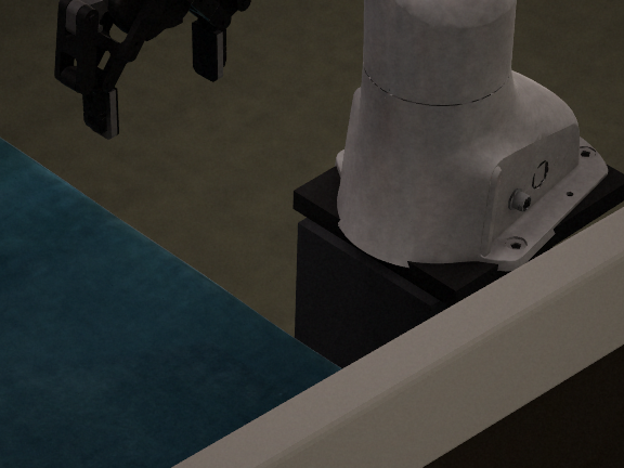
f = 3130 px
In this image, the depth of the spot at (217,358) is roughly 2.3 meters.
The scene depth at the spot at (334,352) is 2.4 meters.
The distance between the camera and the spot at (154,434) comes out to 2.2 meters.
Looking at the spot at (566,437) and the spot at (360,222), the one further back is the spot at (360,222).
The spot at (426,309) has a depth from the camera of 2.3 meters.
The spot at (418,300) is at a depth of 2.3 meters.
